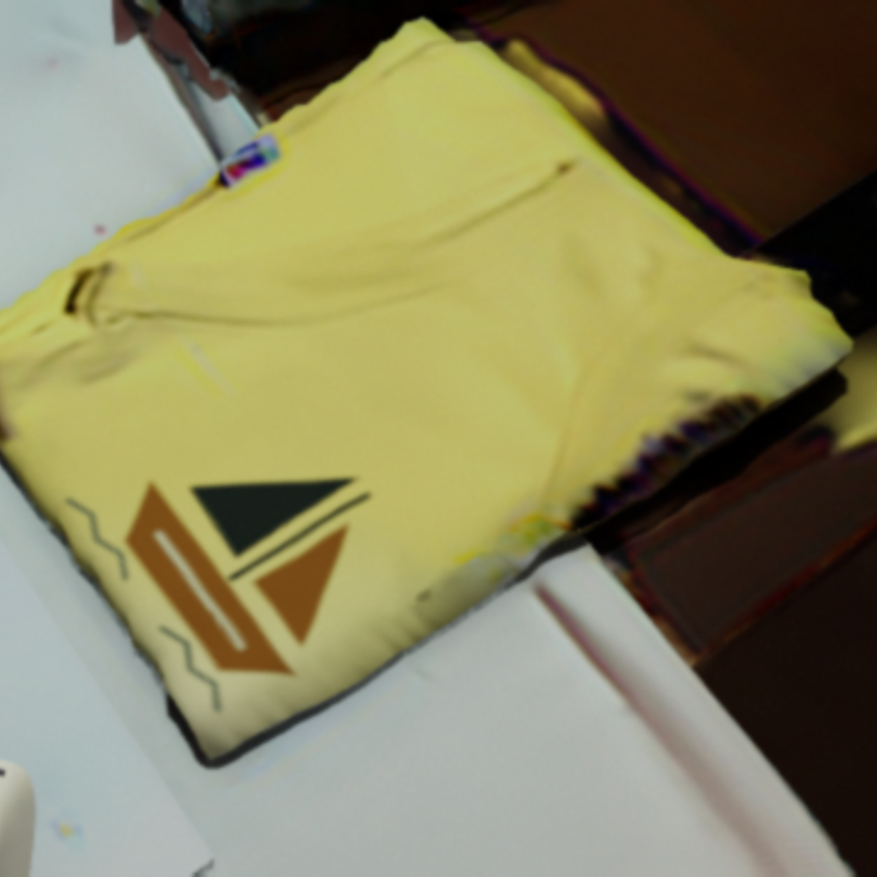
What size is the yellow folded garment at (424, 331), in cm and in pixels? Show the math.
Physical size ≈ 20.4 cm
Endpoints: (84, 569), (638, 182)
Size in pixels = √((638 - 84)² + (569 - 182)²) = 676 px
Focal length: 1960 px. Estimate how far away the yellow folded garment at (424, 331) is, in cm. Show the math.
Depth = focal length × physical size / size in pixels = 1960 × 20.4 / 676 = 59.1 cm
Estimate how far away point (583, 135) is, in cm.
60.9
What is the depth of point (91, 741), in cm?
53.7
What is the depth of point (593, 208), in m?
0.588
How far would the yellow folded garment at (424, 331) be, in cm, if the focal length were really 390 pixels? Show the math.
Depth = focal length × physical size / size in pixels = 390 × 20.4 / 676 = 11.8 cm
